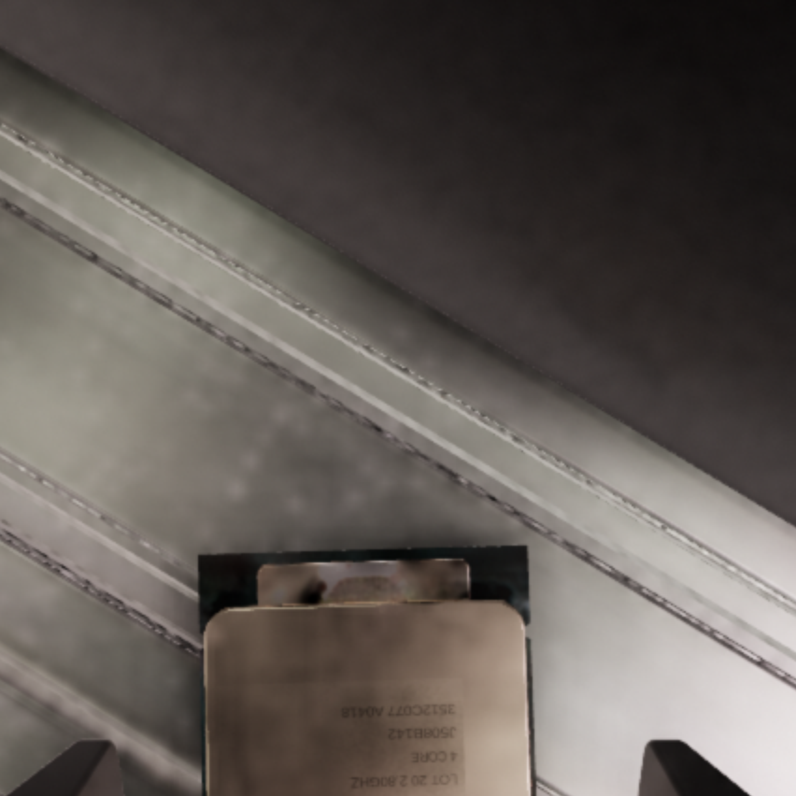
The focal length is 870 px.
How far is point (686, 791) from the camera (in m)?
0.090
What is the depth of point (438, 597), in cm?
11.7
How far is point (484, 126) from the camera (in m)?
0.066
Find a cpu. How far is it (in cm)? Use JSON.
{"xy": [350, 718], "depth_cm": 11.4}
